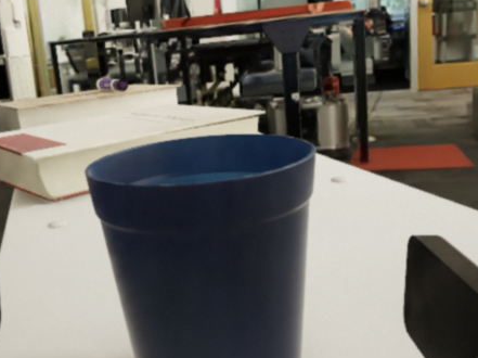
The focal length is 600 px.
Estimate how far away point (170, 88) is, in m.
0.891
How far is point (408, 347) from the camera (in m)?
0.227
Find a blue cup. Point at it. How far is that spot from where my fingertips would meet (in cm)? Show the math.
Where the fingertips would meet: at (201, 263), depth ≈ 13.9 cm
Blue cup: at (244, 250), depth ≈ 16.9 cm
Ahead = object depth − fingertip depth = 16.9 − 13.9 = 3.0 cm
Right of the fingertips ≈ 1.3 cm
Down from the fingertips ≈ 0.0 cm
Straight-line distance = √(ahead² + right² + down²) = √(3.0² + 1.3² + 0.0²) = 3.3 cm
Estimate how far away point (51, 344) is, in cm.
25.7
